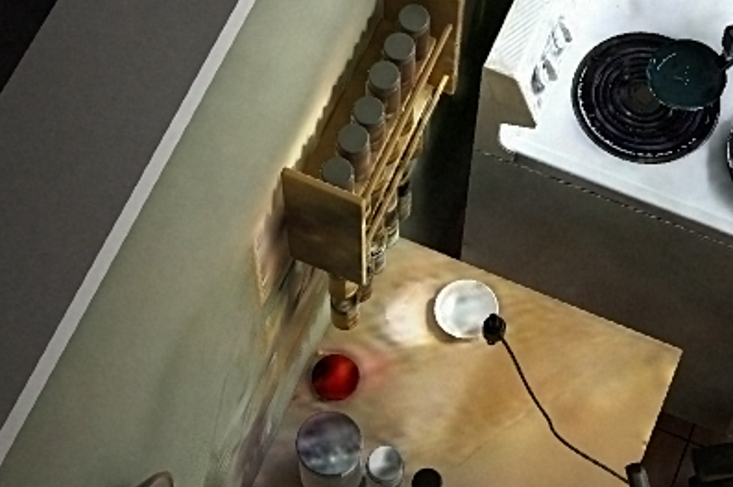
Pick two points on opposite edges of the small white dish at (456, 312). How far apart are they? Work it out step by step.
True size ≈ 9.9 cm
Edge pixels: (445, 331), (484, 284)
Size in the image = √((484 - 445)² + (331 - 284)²) = 61 px
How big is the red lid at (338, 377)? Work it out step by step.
True size ≈ 7.2 cm
Edge pixels: (312, 377), (360, 377)
Size in the image = 360 - 312 = 48 px
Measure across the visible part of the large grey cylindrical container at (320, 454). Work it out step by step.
True size ≈ 8.8 cm
Edge pixels: (299, 457), (361, 457)
Size in the image = 361 - 299 = 62 px
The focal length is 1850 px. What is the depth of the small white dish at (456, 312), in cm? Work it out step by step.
Depth = focal length · true size / size in the image = 1850 · 9.9 / 61 = 300.2 cm
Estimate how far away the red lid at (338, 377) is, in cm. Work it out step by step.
Depth = focal length · true size / size in the image = 1850 · 7.2 / 48 = 277.5 cm
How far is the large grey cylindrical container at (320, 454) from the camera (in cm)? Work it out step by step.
Depth = focal length · true size / size in the image = 1850 · 8.8 / 62 = 262.6 cm
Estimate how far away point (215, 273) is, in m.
2.055
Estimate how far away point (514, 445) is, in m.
2.787
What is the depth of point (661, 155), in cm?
301.8
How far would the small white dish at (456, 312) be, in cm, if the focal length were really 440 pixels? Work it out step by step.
Depth = focal length · true size / size in the image = 440 · 9.9 / 61 = 71.4 cm
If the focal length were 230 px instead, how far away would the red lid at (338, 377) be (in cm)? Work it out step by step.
Depth = focal length · true size / size in the image = 230 · 7.2 / 48 = 34.5 cm
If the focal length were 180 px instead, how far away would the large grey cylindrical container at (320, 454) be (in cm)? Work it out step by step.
Depth = focal length · true size / size in the image = 180 · 8.8 / 62 = 25.5 cm
